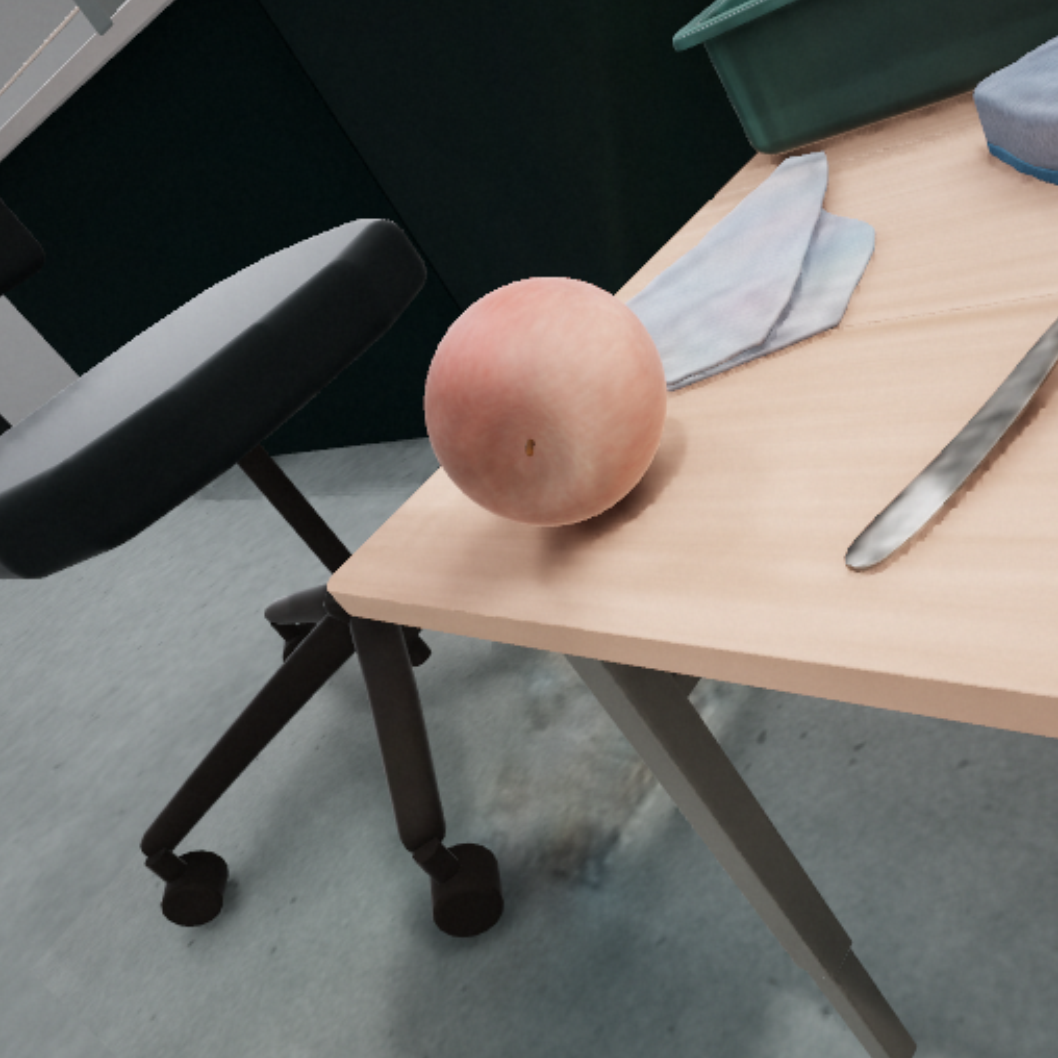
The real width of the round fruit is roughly 71 millimeters.
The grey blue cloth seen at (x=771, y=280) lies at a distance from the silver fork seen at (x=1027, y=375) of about 153 millimeters.
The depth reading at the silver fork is 247 millimeters.
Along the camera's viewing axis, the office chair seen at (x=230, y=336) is 759 millimeters out.
